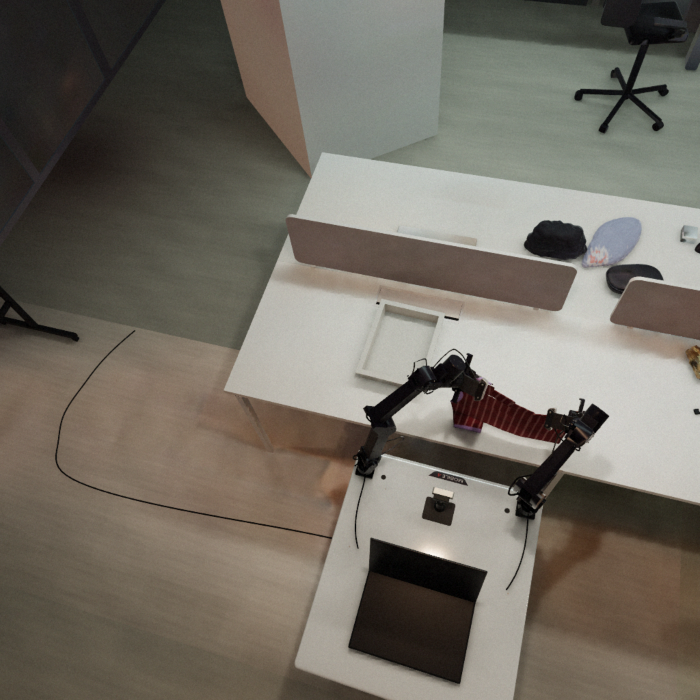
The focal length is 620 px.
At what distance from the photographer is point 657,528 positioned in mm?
2922

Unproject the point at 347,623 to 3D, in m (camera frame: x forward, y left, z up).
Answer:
(2.133, 0.008, -0.938)

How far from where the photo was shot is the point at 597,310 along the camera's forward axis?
104.76 inches

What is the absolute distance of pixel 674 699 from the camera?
2586 millimetres

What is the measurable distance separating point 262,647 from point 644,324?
217.5cm

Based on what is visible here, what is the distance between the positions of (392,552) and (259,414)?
150.7 centimetres

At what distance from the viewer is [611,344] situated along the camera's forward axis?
2576 mm

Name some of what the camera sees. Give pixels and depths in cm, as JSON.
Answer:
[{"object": "laptop", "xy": [420, 616], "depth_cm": 210.8}, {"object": "black bag", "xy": [554, 236], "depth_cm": 269.6}, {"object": "blue leaf-shaped pouch", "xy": [614, 247], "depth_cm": 276.0}]

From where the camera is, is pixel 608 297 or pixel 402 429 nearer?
pixel 402 429

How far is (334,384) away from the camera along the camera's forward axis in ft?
8.47

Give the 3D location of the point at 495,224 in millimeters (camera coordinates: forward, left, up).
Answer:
(2926, -685, 591)

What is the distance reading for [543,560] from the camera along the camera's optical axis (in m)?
2.89

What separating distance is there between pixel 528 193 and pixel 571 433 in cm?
155.3

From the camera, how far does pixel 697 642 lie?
268.0 cm

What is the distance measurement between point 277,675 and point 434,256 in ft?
6.39

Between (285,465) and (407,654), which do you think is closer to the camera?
(407,654)

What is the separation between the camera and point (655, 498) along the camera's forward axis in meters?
2.99

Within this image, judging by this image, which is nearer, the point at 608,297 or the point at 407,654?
the point at 407,654
